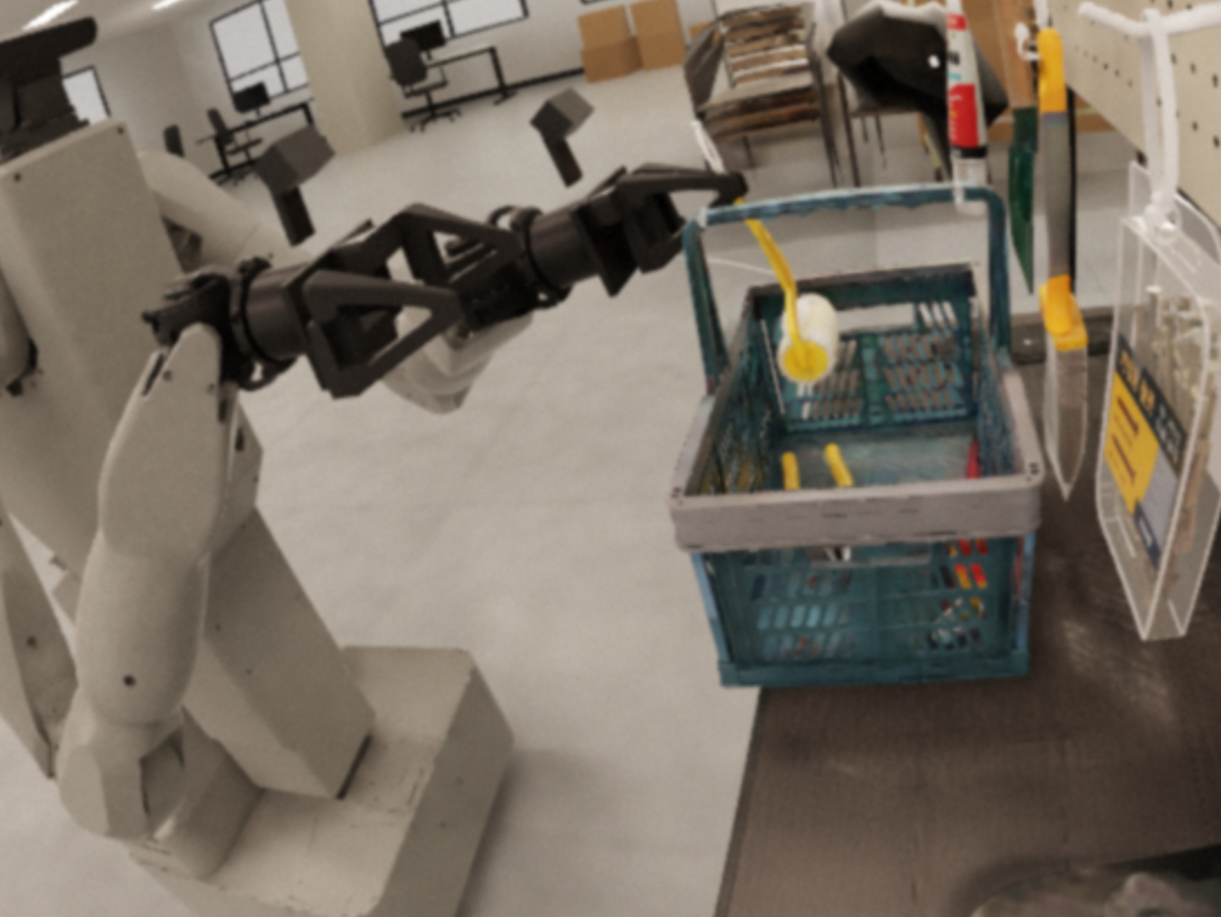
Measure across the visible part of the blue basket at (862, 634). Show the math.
Actual size ≈ 29.7 cm
Opposite edges: (838, 190), (865, 684)
Size in the image = √((865 − 838)² + (684 − 190)²) = 495 px
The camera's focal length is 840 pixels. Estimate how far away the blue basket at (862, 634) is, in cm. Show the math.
Distance = focal length × actual size / size in the image = 840 × 29.7 / 495 = 50.4 cm
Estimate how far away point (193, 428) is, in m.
0.474
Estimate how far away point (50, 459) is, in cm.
72.4
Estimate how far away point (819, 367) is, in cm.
57.7
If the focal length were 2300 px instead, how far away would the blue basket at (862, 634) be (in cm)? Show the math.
Distance = focal length × actual size / size in the image = 2300 × 29.7 / 495 = 138.0 cm
